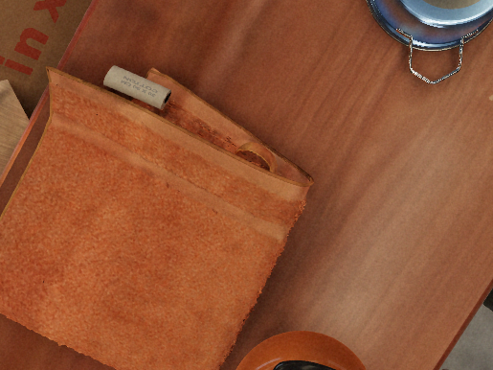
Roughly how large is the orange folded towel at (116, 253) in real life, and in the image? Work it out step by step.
True size ≈ 18.5 cm
Opposite edges: (70, 347), (196, 94)
Size in pixels = √((196 − 70)² + (347 − 94)²) = 283 px
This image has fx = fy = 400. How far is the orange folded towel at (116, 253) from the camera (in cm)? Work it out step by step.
Depth = focal length × true size ÷ size in pixels = 400 × 18.5 ÷ 283 = 26.1 cm
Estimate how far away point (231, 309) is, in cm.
24.8
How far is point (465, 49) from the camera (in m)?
0.276
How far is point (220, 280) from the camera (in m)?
0.247
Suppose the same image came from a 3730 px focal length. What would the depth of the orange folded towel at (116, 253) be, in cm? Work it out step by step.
Depth = focal length × true size ÷ size in pixels = 3730 × 18.5 ÷ 283 = 243.8 cm
